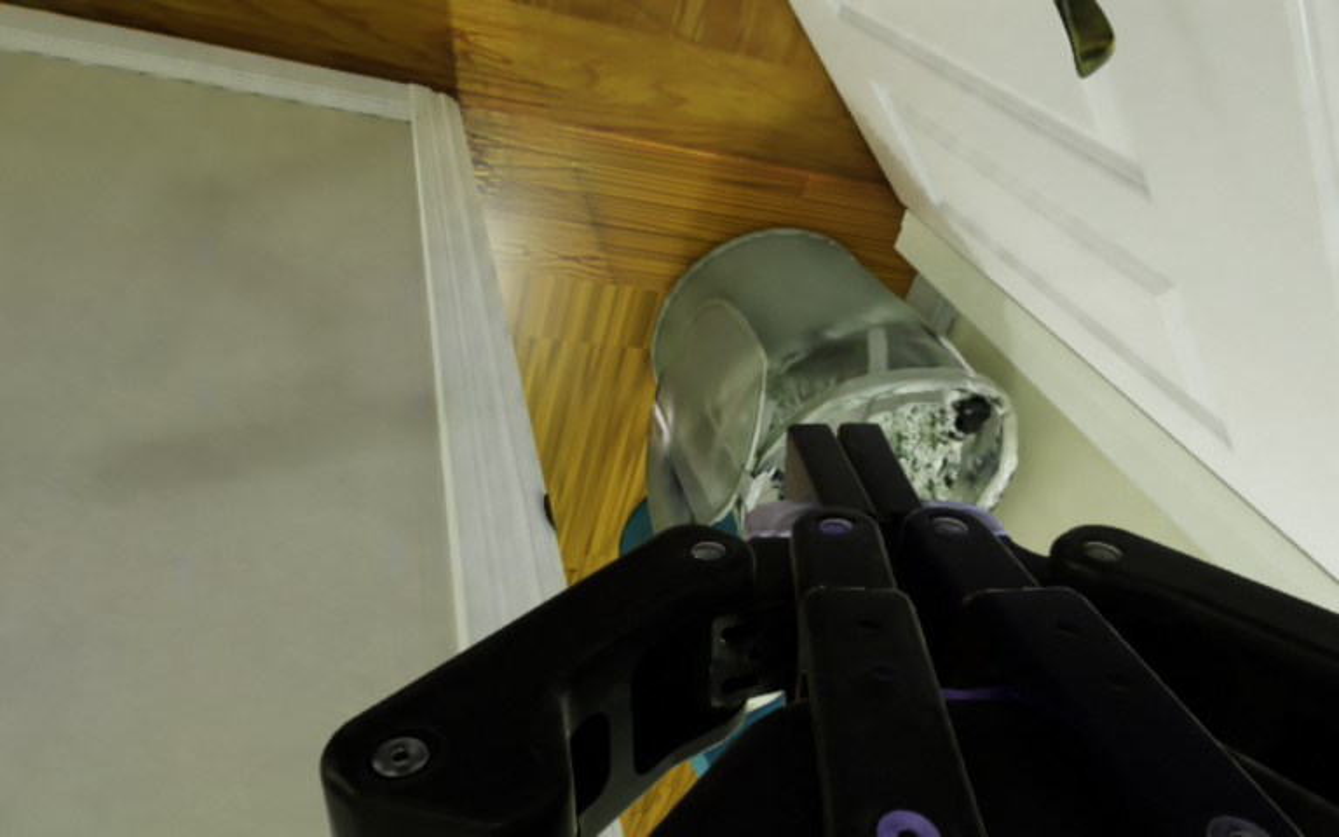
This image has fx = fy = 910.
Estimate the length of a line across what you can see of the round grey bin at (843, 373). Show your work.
Actual size ≈ 52.8 cm
Edge pixels: (655, 394), (965, 361)
Size in pixels = √((965 - 655)² + (394 - 361)²) = 312 px
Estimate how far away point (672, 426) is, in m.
1.53
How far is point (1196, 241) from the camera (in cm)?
67.8
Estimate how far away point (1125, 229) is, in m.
0.78
